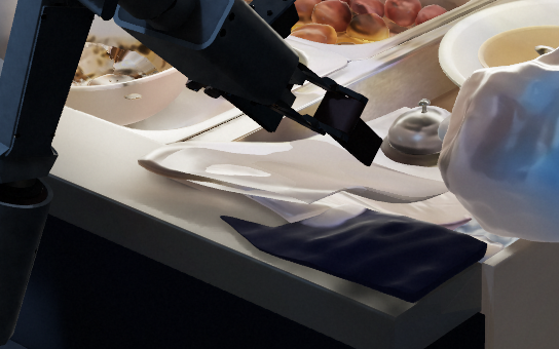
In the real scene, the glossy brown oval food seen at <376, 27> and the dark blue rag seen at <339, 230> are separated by 0.62 m, point to point.
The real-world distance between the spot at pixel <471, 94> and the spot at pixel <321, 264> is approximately 0.17 m.
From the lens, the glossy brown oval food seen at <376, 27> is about 1.94 m away.
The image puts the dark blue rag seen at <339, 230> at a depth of 1.36 m.
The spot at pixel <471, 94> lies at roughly 1.32 m from the camera.
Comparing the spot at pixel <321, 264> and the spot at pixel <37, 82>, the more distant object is the spot at pixel <321, 264>.
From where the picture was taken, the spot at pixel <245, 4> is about 1.03 m away.
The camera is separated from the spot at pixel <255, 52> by 1.05 m.
